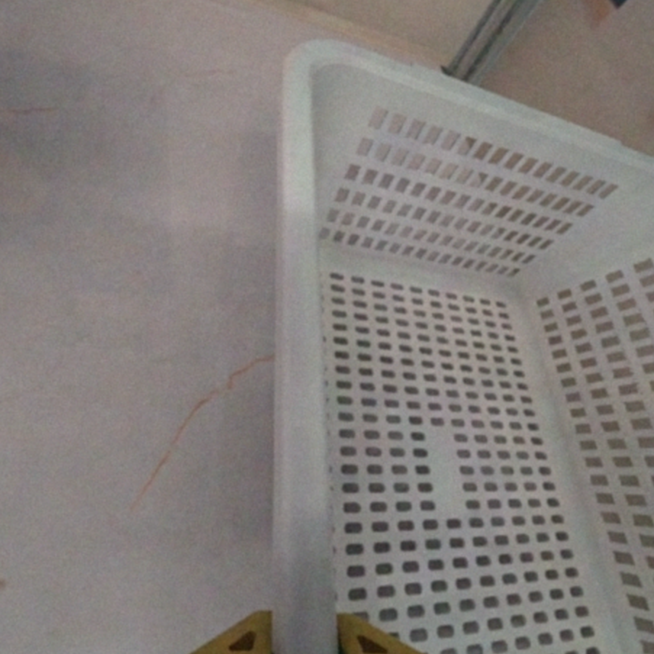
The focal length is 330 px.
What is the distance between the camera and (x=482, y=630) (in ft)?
0.582

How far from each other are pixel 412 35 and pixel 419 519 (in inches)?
21.78

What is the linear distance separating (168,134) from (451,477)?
32.3cm

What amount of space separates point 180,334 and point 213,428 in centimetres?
6.2

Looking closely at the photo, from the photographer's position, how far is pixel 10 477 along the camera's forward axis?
13.2 cm

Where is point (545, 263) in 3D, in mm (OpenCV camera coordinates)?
(157, -45, 278)

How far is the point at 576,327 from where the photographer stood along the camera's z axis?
262 mm

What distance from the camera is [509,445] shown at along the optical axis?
0.235m

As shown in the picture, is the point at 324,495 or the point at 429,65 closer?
the point at 324,495

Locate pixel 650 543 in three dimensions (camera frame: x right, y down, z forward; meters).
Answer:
(0.242, 0.169, 0.287)

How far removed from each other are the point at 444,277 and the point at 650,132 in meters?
0.215

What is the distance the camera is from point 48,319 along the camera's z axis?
0.548 feet

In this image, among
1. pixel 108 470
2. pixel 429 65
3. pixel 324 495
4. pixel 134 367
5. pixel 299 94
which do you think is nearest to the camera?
pixel 324 495

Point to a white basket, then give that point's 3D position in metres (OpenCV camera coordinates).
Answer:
(318, 138), at (-0.008, -0.092, 0.169)

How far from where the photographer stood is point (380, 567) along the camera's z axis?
187mm

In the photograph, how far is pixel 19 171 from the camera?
195mm

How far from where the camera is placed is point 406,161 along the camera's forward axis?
0.192m

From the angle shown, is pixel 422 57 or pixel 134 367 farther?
pixel 422 57
